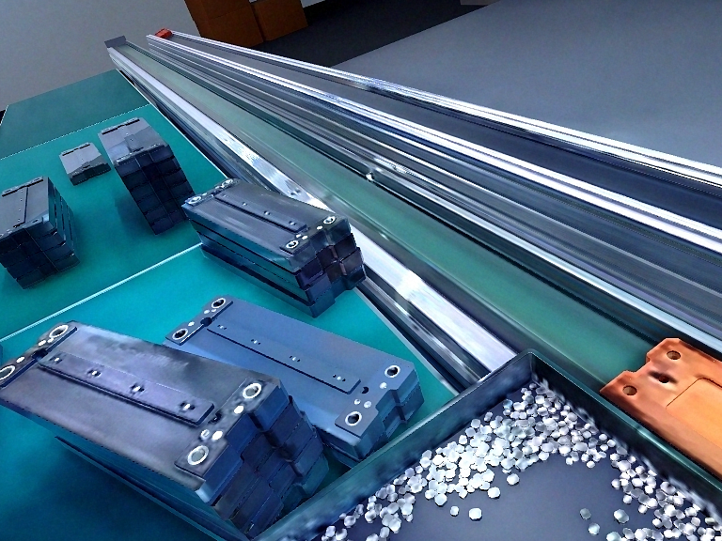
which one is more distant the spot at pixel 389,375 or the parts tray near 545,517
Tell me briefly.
the spot at pixel 389,375
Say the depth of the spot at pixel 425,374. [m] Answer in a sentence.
It's about 0.283 meters away.
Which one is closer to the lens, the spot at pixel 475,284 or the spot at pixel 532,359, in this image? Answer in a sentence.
The spot at pixel 532,359 is in front.
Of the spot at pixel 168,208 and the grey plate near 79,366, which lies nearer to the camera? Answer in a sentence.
Pretty sure it's the grey plate near 79,366.
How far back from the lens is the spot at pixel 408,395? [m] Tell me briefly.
Around 0.254 meters.
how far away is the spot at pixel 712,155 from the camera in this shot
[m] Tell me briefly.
About 0.740 meters from the camera.
